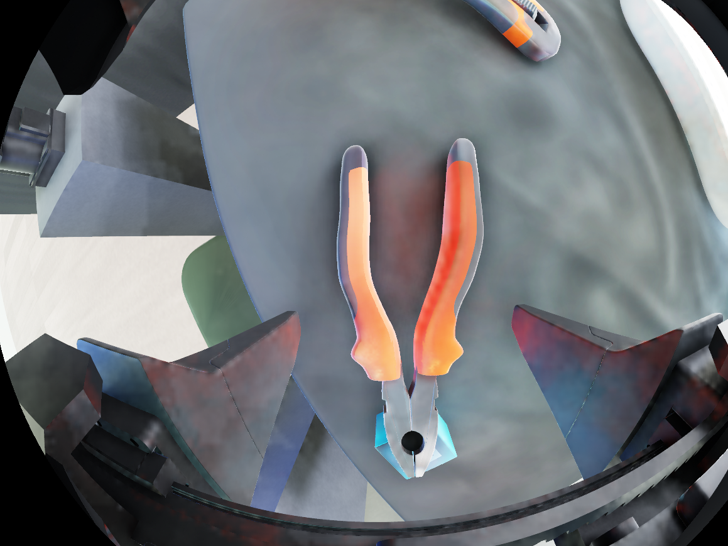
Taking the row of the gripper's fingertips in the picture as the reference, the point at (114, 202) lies above it.
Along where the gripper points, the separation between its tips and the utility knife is 4.2 centimeters.
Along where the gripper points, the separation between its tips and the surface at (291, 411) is 20.4 centimeters.
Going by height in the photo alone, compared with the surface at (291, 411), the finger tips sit higher.
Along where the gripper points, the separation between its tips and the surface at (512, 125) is 5.1 centimeters.
